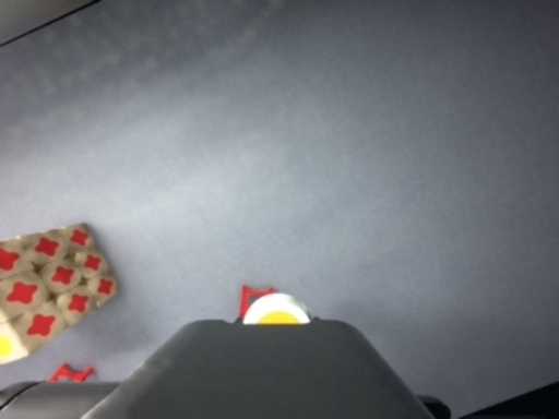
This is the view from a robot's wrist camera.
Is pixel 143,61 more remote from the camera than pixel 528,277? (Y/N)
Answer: N
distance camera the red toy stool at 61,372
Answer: approximately 23.4 centimeters
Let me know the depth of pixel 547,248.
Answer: approximately 22.3 centimeters
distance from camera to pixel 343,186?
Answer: approximately 21.4 centimeters
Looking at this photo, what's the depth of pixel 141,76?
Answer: approximately 19.9 centimeters
